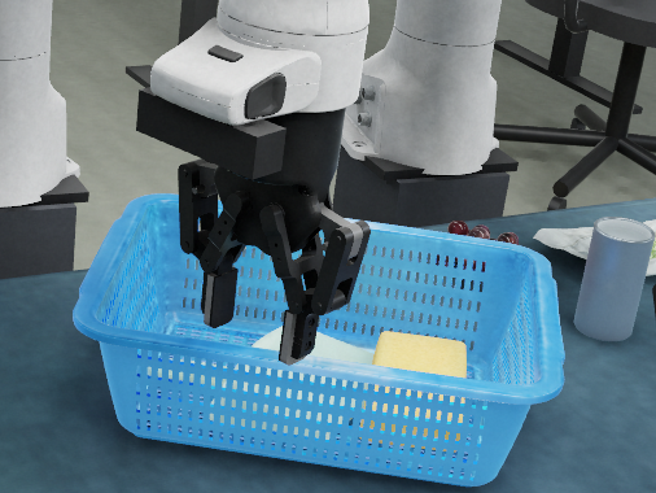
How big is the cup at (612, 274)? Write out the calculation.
True span: about 11.1 cm
Edge pixels: (597, 339), (627, 218)
Span in pixels = sqrt((627 - 597)^2 + (339 - 218)^2) = 125 px
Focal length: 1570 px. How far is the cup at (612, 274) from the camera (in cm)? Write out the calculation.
Depth = focal length * true span / span in pixels = 1570 * 11.1 / 125 = 139.4 cm
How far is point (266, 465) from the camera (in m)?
1.142
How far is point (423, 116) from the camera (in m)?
1.681
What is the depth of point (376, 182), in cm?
172.4
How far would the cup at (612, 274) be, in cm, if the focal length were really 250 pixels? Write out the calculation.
Depth = focal length * true span / span in pixels = 250 * 11.1 / 125 = 22.2 cm
